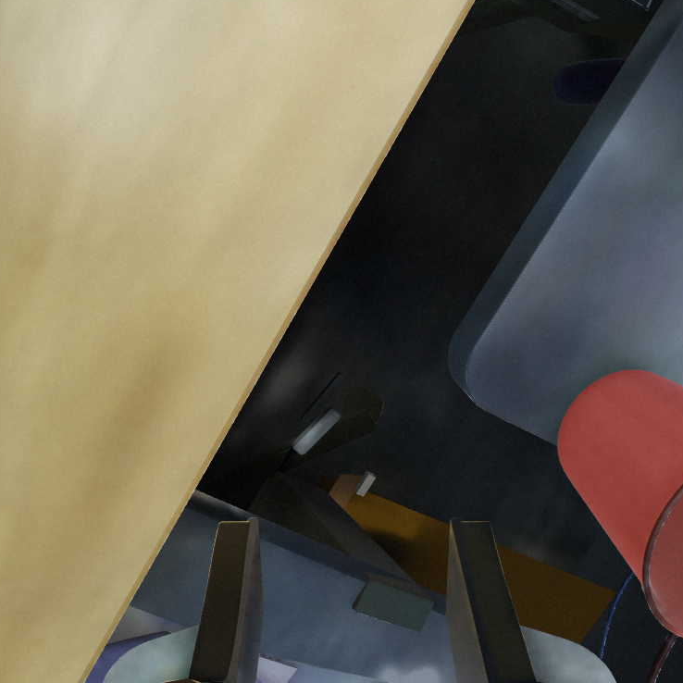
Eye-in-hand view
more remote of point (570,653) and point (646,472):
point (646,472)
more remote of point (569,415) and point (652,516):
point (569,415)
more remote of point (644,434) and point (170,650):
point (644,434)
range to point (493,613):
11.8 centimetres
